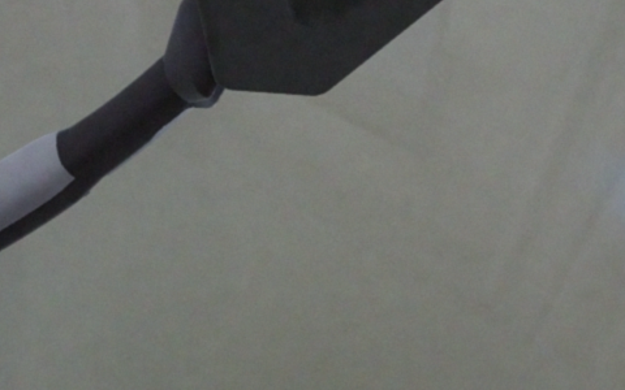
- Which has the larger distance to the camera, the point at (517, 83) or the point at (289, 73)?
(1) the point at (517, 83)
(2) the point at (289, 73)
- (1) the point at (517, 83)
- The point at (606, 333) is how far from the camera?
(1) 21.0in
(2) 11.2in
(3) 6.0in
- (2) 11.2in
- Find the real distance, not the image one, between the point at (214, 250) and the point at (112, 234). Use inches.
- 1.0in.
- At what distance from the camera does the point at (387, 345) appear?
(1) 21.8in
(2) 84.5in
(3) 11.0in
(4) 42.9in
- (3) 11.0in
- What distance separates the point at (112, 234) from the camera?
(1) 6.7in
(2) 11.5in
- (2) 11.5in
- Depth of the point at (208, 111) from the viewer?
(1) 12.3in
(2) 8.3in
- (1) 12.3in
